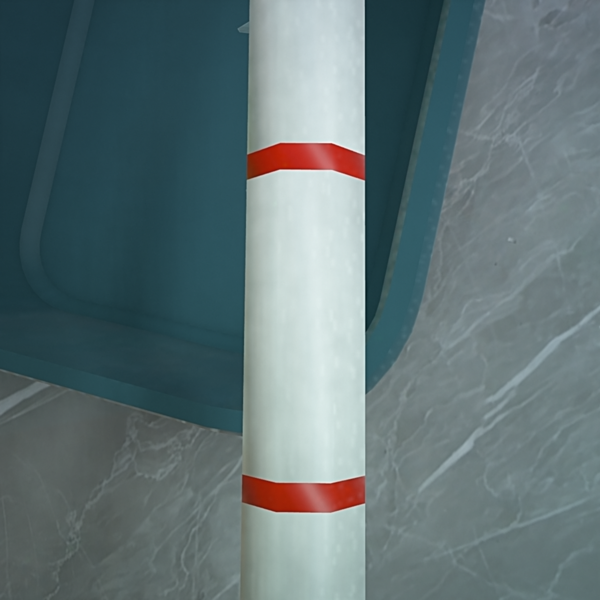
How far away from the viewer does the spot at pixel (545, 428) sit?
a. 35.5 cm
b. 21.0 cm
b.
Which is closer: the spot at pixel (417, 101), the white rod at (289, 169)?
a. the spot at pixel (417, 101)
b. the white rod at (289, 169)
b.
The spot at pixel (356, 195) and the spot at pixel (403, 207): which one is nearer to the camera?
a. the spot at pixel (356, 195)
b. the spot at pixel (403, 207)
a.
